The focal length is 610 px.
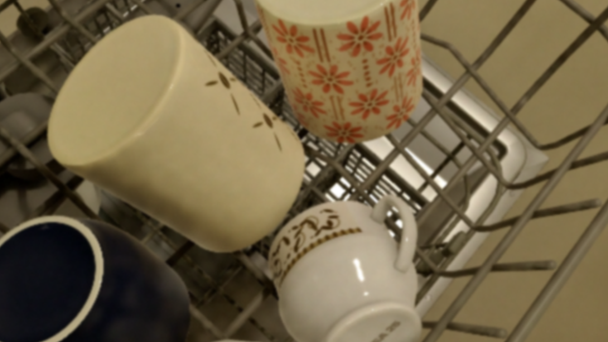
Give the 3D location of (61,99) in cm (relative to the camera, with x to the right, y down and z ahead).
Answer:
(-11.1, -3.3, 28.3)

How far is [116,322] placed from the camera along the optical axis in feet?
0.802

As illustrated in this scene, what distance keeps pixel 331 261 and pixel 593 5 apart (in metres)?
0.950

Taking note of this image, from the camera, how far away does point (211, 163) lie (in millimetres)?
264

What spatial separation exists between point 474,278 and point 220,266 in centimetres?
42.4

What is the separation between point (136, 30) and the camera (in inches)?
10.92

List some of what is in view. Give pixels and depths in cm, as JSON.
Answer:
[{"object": "dark blue mug", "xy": [129, 321], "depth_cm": 24.9}, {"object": "dishwasher rack", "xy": [23, 186], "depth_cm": 36.8}, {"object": "tall cream mug", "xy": [222, 197], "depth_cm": 27.7}, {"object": "white cup", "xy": [323, 256], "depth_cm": 26.8}]

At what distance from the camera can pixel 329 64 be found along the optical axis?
0.951 feet

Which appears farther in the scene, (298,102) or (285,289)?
(298,102)

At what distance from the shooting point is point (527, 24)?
0.993 meters

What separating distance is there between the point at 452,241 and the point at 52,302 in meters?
0.374

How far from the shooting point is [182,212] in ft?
0.912

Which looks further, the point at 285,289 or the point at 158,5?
the point at 158,5

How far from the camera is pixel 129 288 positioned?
0.820ft

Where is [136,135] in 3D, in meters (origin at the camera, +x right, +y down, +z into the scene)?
(-0.065, -0.014, 0.239)

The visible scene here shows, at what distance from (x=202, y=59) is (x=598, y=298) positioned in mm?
798

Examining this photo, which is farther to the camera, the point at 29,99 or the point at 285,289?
the point at 29,99

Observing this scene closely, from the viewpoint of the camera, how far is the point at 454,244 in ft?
1.749
